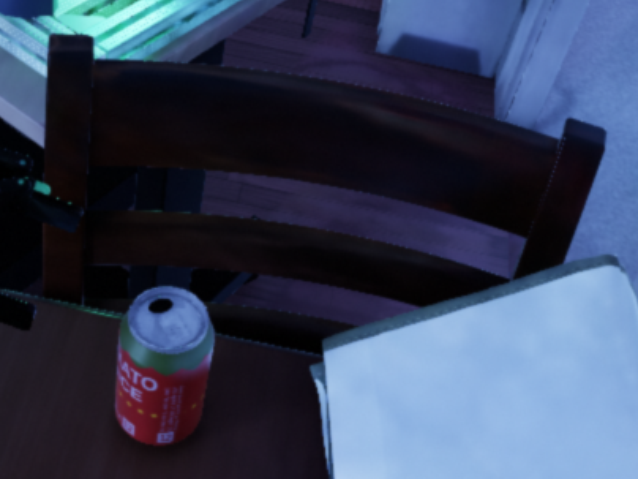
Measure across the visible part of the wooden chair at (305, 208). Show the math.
Real size ≈ 42.1 cm
Edges: (44, 164), (566, 253)
Size in the image = sqrt((566 - 44)^2 + (253 - 164)^2) = 530 px
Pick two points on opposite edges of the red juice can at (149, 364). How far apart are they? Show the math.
Real size ≈ 6.4 cm
Edges: (117, 363), (209, 368)
Size in the image = sqrt((209 - 117)^2 + (368 - 363)^2) = 92 px
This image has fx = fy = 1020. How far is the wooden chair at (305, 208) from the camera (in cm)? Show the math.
Distance from the camera = focal length * real size / size in the image = 1020 * 42.1 / 530 = 81.0 cm
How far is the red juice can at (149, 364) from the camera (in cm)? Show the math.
Distance from the camera = focal length * real size / size in the image = 1020 * 6.4 / 92 = 71.0 cm
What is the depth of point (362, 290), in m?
0.89
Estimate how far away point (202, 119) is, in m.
0.80
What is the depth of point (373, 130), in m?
0.81
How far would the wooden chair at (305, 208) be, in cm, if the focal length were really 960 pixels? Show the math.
Distance from the camera = focal length * real size / size in the image = 960 * 42.1 / 530 = 76.3 cm
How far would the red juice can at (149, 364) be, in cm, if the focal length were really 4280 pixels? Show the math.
Distance from the camera = focal length * real size / size in the image = 4280 * 6.4 / 92 = 297.7 cm
